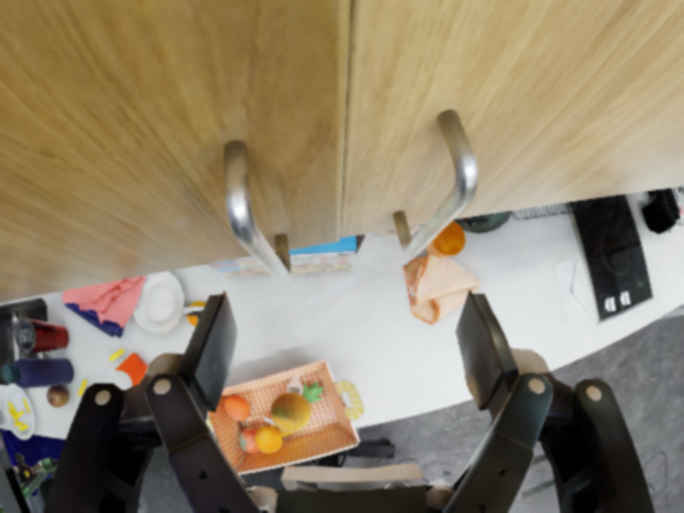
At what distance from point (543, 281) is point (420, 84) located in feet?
2.72

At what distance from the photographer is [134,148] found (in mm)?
89

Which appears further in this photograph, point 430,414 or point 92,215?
point 430,414

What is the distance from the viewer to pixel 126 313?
2.238 ft

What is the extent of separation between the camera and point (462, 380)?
0.69 metres

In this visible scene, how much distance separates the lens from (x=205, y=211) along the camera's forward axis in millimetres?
147

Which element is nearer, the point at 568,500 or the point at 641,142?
the point at 568,500

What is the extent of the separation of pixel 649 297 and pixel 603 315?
252 millimetres

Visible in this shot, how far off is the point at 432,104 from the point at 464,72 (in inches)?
0.70

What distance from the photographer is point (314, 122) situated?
100 millimetres

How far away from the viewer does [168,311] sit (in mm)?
706

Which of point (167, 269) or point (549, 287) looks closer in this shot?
point (167, 269)

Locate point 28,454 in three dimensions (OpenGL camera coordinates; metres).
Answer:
(-1.381, -0.874, -0.816)

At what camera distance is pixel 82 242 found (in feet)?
0.47

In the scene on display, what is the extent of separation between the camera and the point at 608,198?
0.81m

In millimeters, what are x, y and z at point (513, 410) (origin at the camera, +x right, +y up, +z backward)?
(43, -38, -70)

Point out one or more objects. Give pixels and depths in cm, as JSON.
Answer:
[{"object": "peach cloth", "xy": [429, 289], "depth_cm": 71.7}, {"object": "dark purple bottle", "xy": [44, 376], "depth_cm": 54.7}, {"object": "white plate", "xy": [11, 396], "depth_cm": 62.2}, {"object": "dark red tumbler", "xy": [46, 341], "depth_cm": 58.4}]

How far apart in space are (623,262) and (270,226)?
3.479 feet
